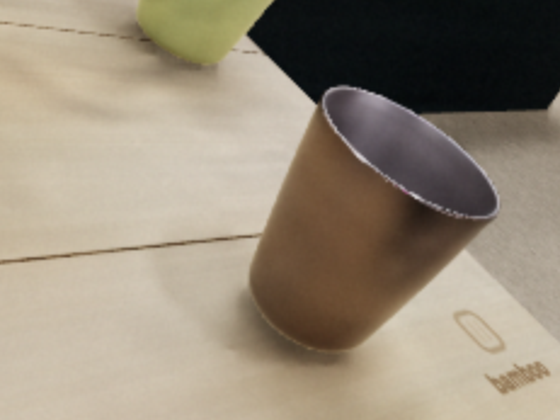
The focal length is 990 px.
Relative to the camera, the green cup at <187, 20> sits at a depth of 20.6 inches.
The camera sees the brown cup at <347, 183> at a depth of 13.1 inches.
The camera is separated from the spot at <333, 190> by 13.3 inches.
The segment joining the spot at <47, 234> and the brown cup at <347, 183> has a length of 4.3 inches.
